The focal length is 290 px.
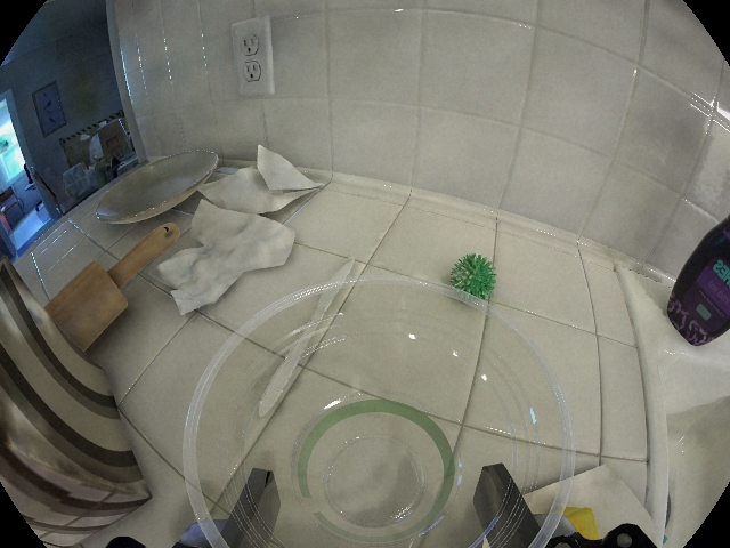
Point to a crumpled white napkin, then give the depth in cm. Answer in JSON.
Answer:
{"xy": [234, 234], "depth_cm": 27.3}

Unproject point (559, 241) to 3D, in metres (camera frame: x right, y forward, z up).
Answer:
(0.233, 0.291, 0.039)

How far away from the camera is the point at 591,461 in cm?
12.2

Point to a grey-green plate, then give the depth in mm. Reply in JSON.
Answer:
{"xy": [151, 192], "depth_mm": 374}

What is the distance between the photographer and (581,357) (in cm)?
18.1

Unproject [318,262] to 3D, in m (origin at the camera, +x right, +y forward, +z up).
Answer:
(-0.042, 0.260, 0.011)

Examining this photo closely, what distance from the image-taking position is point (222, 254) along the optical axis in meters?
0.260

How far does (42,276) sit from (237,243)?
372 millimetres

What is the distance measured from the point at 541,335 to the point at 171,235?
13.66 inches

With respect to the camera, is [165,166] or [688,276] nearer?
[688,276]

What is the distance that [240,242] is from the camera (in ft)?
0.881

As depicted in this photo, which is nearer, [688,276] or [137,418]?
[137,418]

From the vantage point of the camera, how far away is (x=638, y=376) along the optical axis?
0.525 ft

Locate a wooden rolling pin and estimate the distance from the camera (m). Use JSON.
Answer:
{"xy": [98, 296], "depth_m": 0.170}

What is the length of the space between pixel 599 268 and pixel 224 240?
1.353ft

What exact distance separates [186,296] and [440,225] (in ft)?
0.857

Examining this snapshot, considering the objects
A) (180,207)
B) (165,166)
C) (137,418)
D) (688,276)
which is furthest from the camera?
(165,166)

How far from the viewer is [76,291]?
0.511 ft

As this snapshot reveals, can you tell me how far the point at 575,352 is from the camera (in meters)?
0.185

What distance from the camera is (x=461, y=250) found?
27.4 centimetres

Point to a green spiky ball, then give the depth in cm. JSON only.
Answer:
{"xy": [465, 279], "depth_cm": 21.4}
